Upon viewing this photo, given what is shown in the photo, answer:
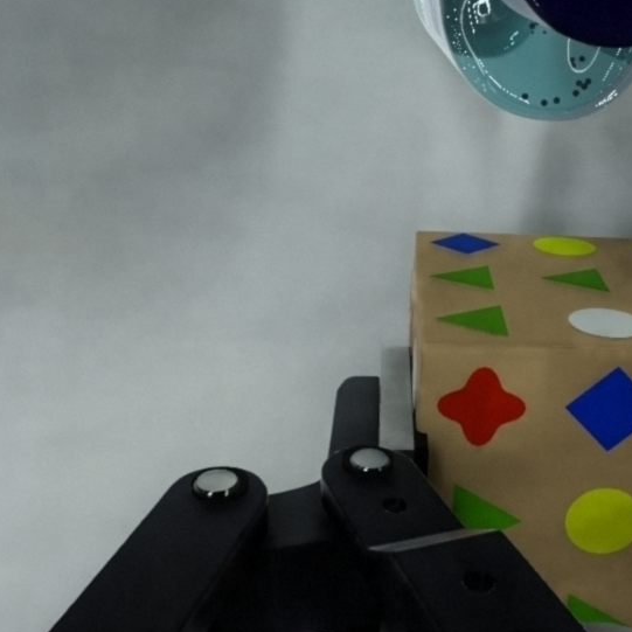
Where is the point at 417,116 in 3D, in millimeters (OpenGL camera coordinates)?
(23, 44, -209)

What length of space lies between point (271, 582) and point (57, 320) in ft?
0.438

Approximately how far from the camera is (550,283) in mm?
148

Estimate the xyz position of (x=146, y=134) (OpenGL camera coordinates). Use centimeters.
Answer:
(-3.8, 4.0, -21.3)

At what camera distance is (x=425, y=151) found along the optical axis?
21.2 centimetres

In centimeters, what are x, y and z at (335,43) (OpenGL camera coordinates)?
(0.4, 5.9, -20.4)

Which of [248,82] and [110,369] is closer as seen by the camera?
[248,82]

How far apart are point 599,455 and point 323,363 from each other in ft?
0.357

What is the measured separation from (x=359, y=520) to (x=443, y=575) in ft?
0.060

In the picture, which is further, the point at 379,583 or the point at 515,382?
the point at 515,382

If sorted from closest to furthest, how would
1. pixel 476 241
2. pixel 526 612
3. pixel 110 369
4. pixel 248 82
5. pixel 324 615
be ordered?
pixel 526 612, pixel 324 615, pixel 476 241, pixel 248 82, pixel 110 369

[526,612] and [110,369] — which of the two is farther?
[110,369]

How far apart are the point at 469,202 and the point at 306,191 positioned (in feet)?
0.122

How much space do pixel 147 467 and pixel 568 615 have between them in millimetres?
172

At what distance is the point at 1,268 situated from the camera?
0.743 ft

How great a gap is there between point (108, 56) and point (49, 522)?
0.121m

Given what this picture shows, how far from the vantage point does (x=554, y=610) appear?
0.282 ft

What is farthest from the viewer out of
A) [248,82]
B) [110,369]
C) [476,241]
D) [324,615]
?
[110,369]

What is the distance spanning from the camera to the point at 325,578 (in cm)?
11.5

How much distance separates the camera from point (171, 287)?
22.6 centimetres

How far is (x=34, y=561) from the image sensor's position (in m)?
0.256

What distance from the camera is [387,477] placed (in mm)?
116

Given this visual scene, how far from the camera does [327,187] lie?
216 millimetres
